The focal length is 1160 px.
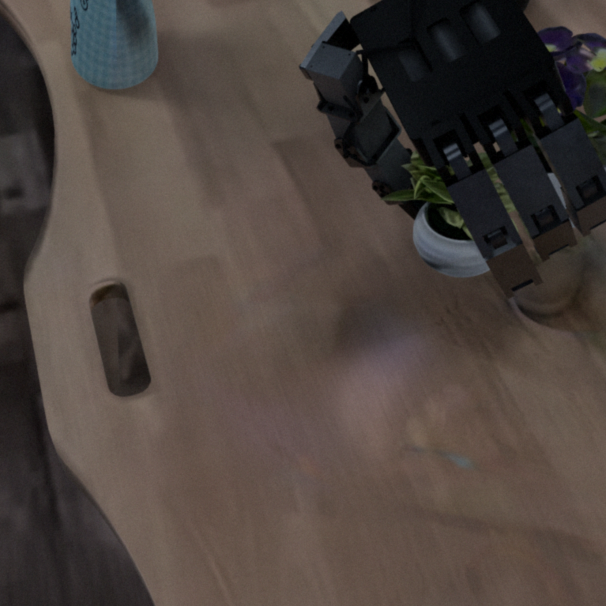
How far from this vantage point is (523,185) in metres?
0.717

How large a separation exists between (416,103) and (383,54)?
0.050 m

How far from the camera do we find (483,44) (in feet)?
2.413

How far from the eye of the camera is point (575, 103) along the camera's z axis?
0.818 metres

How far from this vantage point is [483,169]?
709 millimetres

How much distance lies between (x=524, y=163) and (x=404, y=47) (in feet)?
0.394

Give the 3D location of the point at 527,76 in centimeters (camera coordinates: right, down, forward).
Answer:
(13.8, -13.9, 70.7)

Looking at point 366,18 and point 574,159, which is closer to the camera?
point 574,159

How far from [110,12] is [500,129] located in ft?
1.425

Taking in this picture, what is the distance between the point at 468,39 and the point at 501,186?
110mm

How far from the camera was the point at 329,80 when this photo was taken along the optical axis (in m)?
0.768

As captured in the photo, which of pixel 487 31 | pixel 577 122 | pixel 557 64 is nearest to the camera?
pixel 577 122

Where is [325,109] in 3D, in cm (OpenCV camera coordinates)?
(1.6, -13.6, 80.5)

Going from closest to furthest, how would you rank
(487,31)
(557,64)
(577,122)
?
(577,122) < (487,31) < (557,64)

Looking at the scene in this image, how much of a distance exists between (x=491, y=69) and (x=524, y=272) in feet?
0.449

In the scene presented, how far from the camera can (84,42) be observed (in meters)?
1.041

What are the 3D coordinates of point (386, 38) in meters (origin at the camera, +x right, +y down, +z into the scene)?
(0.056, -0.178, 0.769)

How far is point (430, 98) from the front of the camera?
2.408 feet

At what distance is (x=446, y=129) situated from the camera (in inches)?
28.11

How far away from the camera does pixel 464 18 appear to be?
30.29 inches

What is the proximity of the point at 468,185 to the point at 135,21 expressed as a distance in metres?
0.426

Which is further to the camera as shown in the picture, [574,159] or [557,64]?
[557,64]

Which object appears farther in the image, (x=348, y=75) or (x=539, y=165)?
(x=348, y=75)
